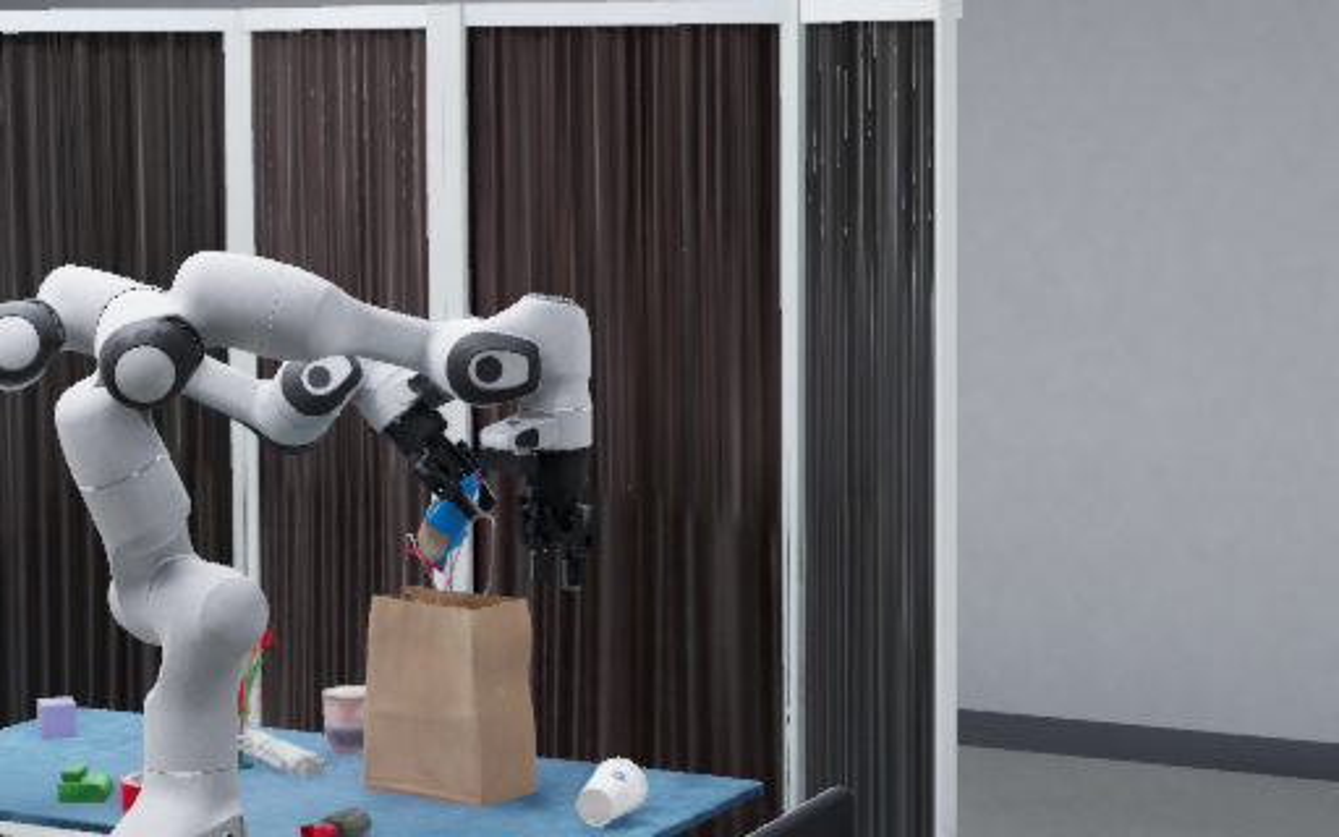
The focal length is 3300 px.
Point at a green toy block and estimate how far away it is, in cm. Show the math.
Pixel: (82, 788)
Edge pixels: (57, 783), (112, 783)
Size in pixels = 112 − 57 = 55 px
Real size ≈ 7.3 cm
Depth = focal length × real size ÷ size in pixels = 3300 × 7.3 ÷ 55 = 438.0 cm
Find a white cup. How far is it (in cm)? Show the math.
Pixel: (626, 793)
Edge pixels: (575, 808), (640, 775)
Size in pixels = √((640 − 575)² + (808 − 775)²) = 73 px
Real size ≈ 9.9 cm
Depth = focal length × real size ÷ size in pixels = 3300 × 9.9 ÷ 73 = 447.5 cm
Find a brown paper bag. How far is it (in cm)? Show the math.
Pixel: (464, 668)
Edge pixels: (366, 671), (528, 676)
Size in pixels = √((528 − 366)² + (676 − 671)²) = 162 px
Real size ≈ 22.5 cm
Depth = focal length × real size ÷ size in pixels = 3300 × 22.5 ÷ 162 = 458.3 cm
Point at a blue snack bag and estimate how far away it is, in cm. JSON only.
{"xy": [440, 527], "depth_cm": 433.9}
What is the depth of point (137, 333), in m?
3.708
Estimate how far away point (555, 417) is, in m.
3.867
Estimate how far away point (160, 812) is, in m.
3.878
